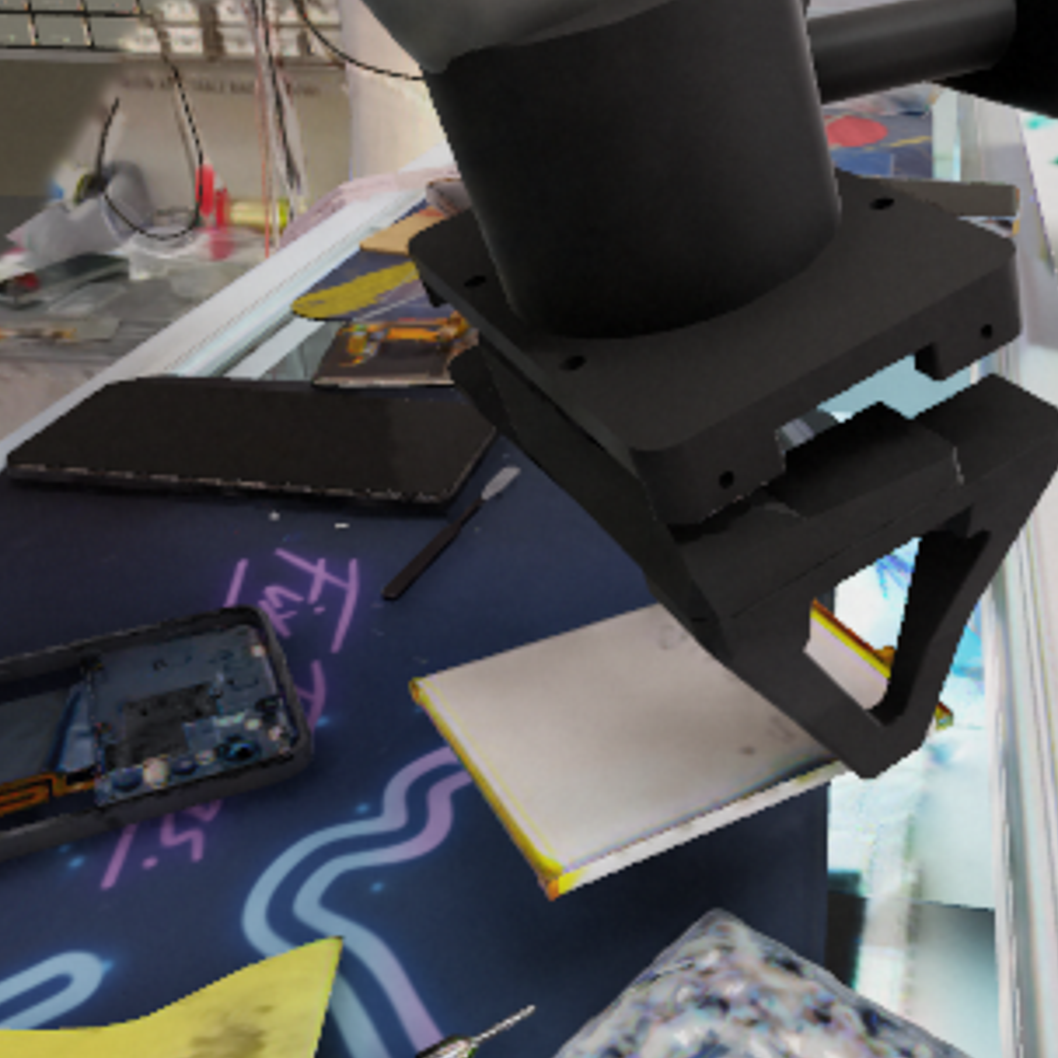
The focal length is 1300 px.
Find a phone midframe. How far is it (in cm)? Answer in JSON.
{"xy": [200, 668], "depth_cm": 34.9}
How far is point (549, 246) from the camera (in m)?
0.187
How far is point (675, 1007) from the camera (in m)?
0.247
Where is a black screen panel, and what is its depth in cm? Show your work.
Pixel: (179, 417)
Edge pixels: (49, 423), (477, 452)
Size in pixels = √((477 - 49)² + (452 - 423)²) = 429 px
Actual size ≈ 16.1 cm
Distance from the camera = focal length × actual size / size in pixels = 1300 × 16.1 / 429 = 48.8 cm
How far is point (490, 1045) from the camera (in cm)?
24.8
